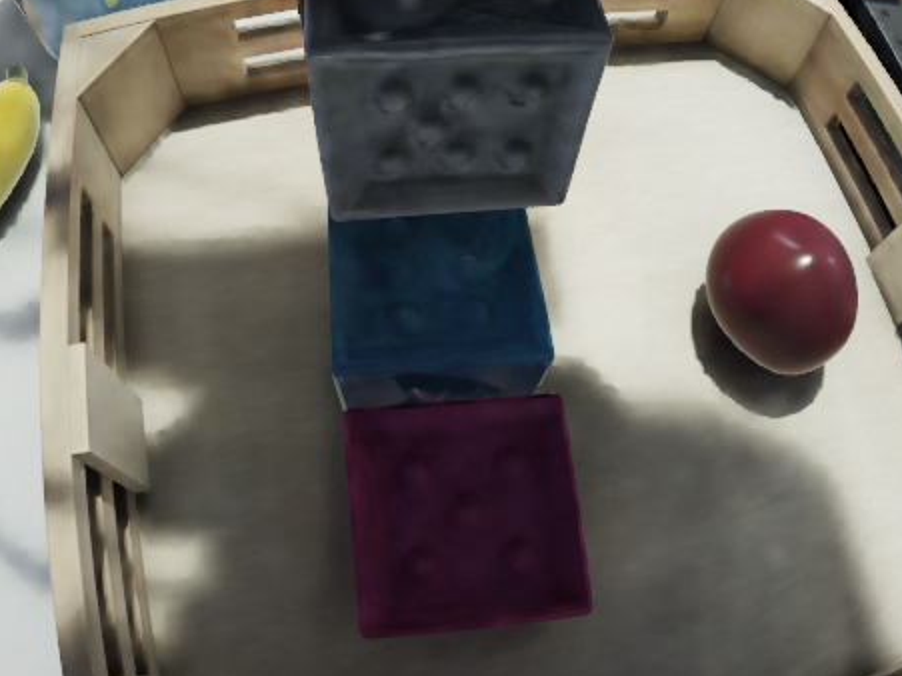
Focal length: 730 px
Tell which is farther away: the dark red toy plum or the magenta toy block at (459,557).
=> The dark red toy plum is deeper.
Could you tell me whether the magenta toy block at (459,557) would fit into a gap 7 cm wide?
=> yes
